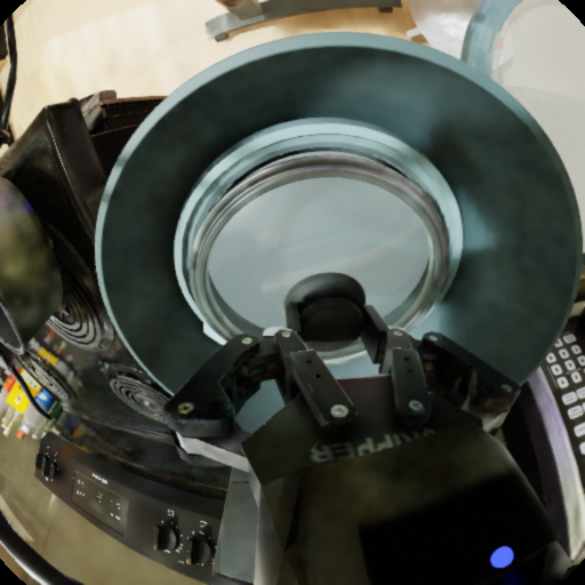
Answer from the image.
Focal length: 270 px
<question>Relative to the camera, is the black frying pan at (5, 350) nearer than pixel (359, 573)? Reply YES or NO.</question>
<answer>NO.</answer>
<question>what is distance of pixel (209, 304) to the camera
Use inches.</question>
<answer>7.6 inches.</answer>
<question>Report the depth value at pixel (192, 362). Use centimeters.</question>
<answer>22.3 centimeters.</answer>
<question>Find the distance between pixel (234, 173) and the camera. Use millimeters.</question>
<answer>141 millimeters.</answer>
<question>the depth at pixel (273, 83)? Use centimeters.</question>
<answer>8.9 centimeters.</answer>
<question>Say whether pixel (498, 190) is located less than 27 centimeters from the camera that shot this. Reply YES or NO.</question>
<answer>YES.</answer>
